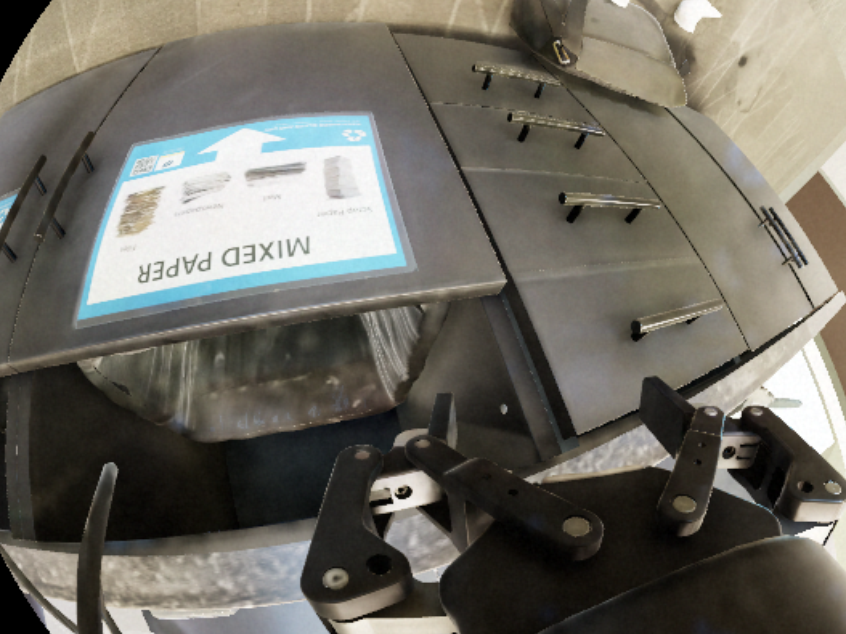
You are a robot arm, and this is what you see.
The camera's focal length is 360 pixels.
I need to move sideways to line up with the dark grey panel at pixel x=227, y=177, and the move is 25.6 centimeters to the left.
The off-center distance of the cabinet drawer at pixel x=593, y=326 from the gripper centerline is 6.8 centimeters to the right.
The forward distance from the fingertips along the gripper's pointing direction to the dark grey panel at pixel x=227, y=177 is 12.8 centimeters.
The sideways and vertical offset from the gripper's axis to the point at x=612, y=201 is 11.1 centimeters to the right and 11.0 centimeters up.
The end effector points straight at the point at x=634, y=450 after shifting 8.4 centimeters to the right and 7.6 centimeters down.
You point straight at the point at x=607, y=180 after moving 14.5 centimeters to the right and 14.8 centimeters up.
